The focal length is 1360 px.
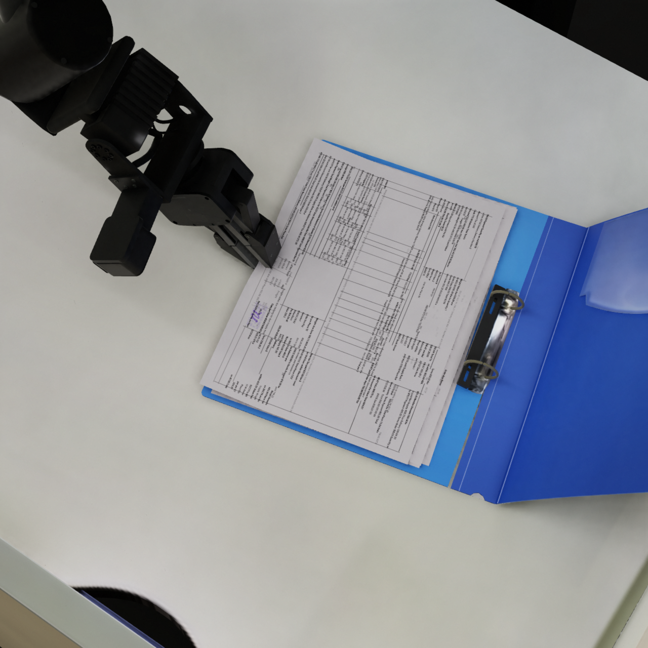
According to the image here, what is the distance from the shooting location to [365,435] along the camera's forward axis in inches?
50.22

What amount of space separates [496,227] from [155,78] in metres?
0.388

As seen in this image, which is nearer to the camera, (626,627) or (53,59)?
(53,59)

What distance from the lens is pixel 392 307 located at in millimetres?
1334

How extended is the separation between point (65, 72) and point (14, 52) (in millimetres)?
47

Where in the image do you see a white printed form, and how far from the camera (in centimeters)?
(446, 375), 130.6 centimeters

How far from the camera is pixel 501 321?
133.4cm

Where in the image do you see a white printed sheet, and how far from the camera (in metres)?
(433, 446), 1.277 metres

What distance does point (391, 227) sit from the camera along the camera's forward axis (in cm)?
137.2

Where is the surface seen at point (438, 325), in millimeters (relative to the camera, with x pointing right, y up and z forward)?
(111, -1, 1327)

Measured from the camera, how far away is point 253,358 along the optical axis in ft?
4.272

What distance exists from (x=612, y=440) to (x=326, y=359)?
11.37 inches

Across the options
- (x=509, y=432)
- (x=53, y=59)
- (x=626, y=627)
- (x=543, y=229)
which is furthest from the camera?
(x=543, y=229)

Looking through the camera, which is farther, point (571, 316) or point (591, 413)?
point (571, 316)

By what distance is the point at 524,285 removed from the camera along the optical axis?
1.354 m

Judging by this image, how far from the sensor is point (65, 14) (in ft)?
3.684

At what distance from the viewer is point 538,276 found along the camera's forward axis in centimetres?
135.9

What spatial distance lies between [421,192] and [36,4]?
45.5cm

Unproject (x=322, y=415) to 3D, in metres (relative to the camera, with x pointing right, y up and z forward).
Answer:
(-0.001, -0.087, 1.283)
